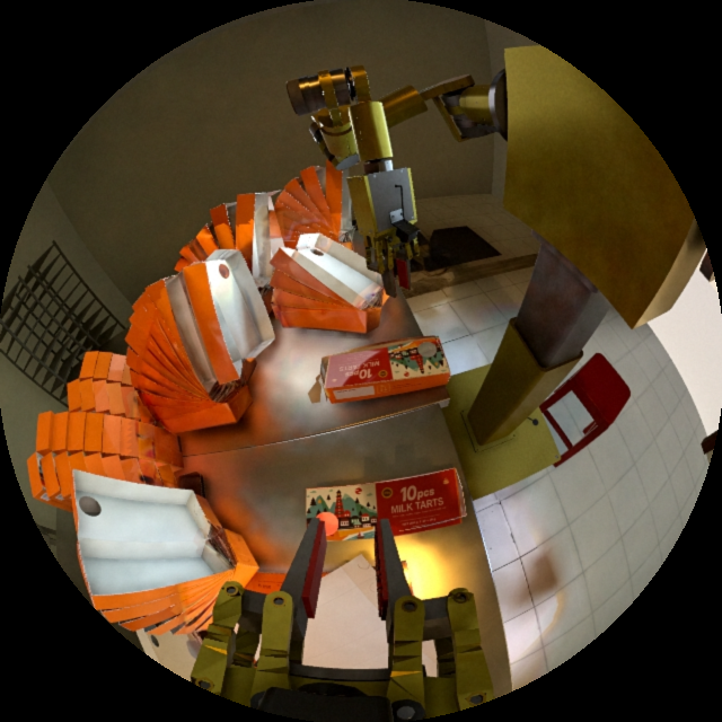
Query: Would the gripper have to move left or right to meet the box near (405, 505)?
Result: right
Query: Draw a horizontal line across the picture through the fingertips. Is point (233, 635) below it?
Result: yes
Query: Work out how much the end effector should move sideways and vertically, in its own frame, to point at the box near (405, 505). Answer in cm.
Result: right by 7.5 / down by 13.2
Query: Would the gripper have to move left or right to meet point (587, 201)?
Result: right
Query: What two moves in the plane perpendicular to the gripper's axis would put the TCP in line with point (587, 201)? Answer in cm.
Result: right by 26.9 / up by 28.4
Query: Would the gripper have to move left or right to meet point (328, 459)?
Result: left
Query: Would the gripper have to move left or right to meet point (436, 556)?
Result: right
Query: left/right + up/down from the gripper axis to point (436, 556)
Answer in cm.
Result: right by 13.2 / down by 23.6
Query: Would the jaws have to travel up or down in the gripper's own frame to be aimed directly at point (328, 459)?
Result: down
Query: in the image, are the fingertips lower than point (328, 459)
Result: yes
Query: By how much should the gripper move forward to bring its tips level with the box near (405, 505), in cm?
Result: 21.1
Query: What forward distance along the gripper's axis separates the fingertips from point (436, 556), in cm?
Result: 18.6
